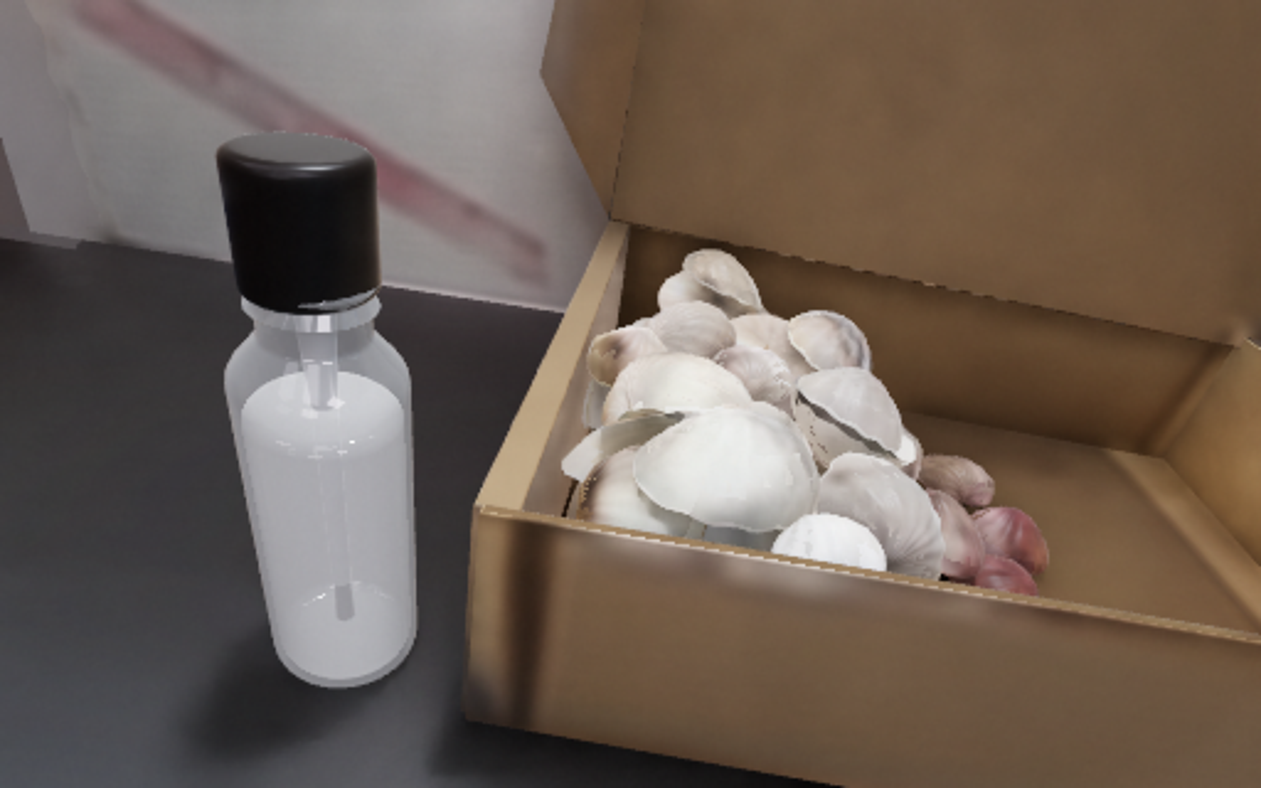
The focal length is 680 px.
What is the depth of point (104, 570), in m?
0.120
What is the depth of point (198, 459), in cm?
14.7
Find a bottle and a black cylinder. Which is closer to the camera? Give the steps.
Bottle: pixel (331, 594), depth ≈ 9.5 cm
Black cylinder: pixel (311, 195), depth ≈ 7.0 cm
Depths: 7.0 < 9.5
Closer to the camera: black cylinder
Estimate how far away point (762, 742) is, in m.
0.102
